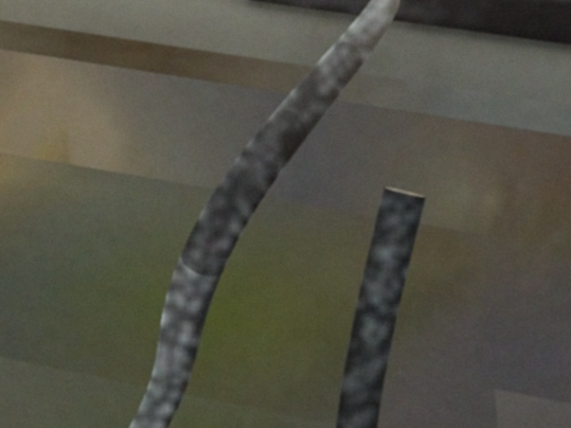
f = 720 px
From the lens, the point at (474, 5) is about 33.5 cm away.
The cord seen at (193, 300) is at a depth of 14.6 cm.
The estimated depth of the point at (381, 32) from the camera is 20.4 cm.
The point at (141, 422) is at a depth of 18.7 cm.
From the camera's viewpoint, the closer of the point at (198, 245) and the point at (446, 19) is the point at (198, 245).
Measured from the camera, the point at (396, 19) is 34.7 cm away.
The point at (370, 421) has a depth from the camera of 8.8 cm.
